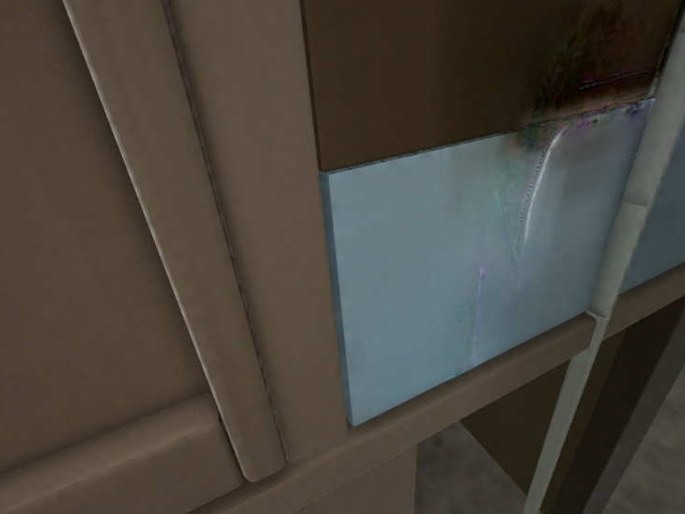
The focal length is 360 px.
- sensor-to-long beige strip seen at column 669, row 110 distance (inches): 5.7
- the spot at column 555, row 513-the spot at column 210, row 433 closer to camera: spot at column 210, row 433
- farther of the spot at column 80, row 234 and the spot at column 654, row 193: spot at column 654, row 193
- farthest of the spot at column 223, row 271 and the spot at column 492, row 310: spot at column 492, row 310
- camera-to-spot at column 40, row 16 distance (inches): 2.8
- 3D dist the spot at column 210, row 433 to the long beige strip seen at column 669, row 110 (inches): 8.3
